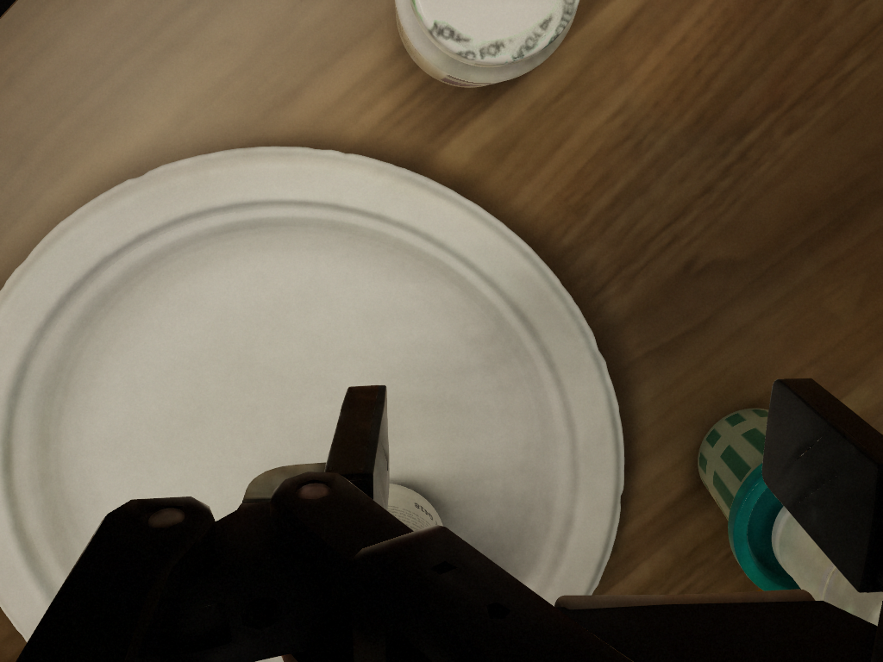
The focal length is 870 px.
Is point <196, 196> sitting left or right of the fingertips?
I'm going with left.
Could you tell me how far to the left or right point <303, 168> is from the fingers?
6.3 centimetres left, more or less.
Find the left/right offset of point <580, 392> relative to the tips of the gripper.
2.4 centimetres right, roughly.
